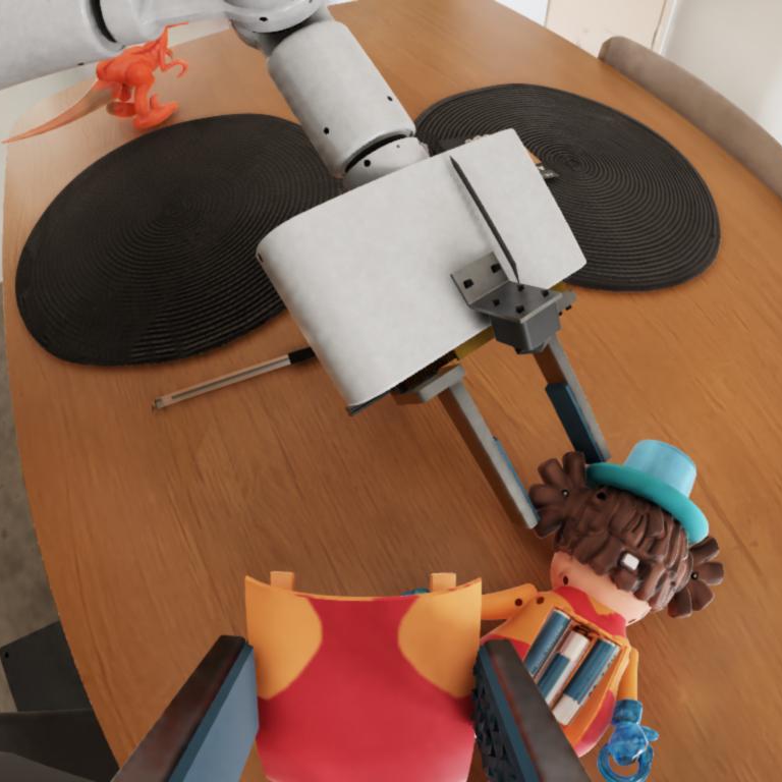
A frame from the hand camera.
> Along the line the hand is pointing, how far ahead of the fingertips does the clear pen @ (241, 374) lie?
approximately 28.5 centimetres
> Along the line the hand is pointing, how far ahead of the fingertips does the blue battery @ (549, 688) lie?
approximately 11.6 centimetres
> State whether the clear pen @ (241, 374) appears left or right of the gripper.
left
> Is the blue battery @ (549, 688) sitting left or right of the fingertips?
right
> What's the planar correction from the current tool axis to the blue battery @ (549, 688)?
right: 8.6 centimetres / down: 8.2 centimetres
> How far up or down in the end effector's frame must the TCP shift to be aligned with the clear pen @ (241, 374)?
up: 7.9 centimetres
